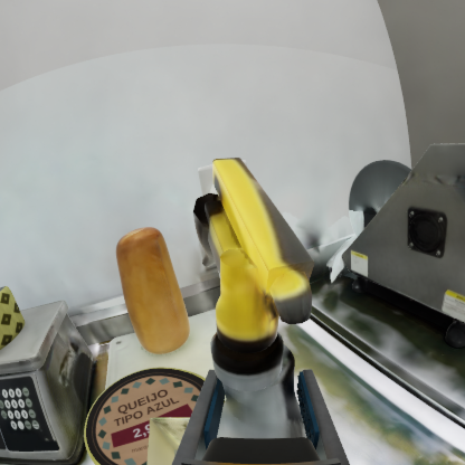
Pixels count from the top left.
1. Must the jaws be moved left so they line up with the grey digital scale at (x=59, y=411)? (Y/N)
Y
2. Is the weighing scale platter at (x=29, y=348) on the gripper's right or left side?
Left
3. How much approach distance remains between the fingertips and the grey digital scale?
9.5 cm
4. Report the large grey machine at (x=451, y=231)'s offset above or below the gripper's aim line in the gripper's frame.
Up 8.2 cm
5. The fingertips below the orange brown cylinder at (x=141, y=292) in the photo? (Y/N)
Y
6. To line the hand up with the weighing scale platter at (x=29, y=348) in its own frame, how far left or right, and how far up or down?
Left 38.5 cm and down 11.1 cm
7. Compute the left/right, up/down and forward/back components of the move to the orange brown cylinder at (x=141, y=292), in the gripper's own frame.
Left 22.4 cm, down 3.4 cm and forward 29.4 cm
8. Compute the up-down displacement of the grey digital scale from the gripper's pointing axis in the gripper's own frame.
Down 20.2 cm
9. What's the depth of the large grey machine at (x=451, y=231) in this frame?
34.6 cm
